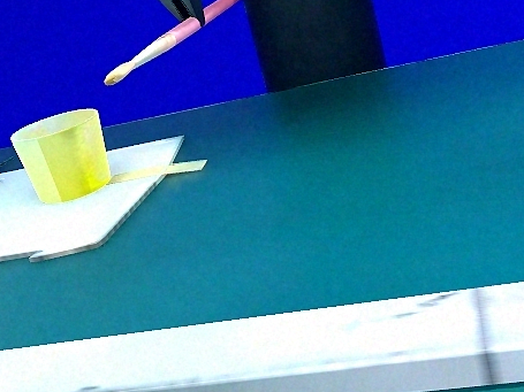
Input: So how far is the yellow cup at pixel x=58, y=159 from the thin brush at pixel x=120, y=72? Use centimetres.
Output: 17.5 cm
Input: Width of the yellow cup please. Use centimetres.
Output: 5.6 cm
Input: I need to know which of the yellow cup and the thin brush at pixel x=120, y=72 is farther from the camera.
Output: the yellow cup
